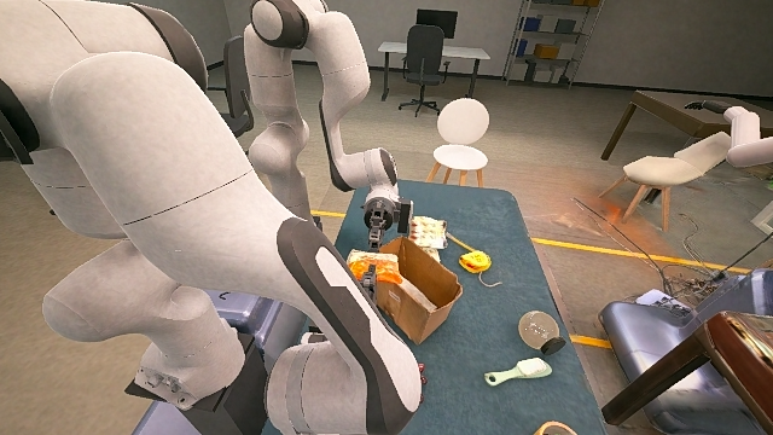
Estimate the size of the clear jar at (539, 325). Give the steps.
Actual size: about 9.2 cm
Edge pixels: (521, 338), (552, 317)
Apparent size = sqrt((552 - 521)^2 + (338 - 317)^2) = 37 px
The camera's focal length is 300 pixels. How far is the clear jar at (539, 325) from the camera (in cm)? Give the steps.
Depth = focal length * actual size / apparent size = 300 * 9.2 / 37 = 74.6 cm
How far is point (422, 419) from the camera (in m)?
0.637
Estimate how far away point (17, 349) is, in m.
1.445
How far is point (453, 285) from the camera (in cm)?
77.2
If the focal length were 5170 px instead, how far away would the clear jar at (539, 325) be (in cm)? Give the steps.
Depth = focal length * actual size / apparent size = 5170 * 9.2 / 37 = 1285.5 cm
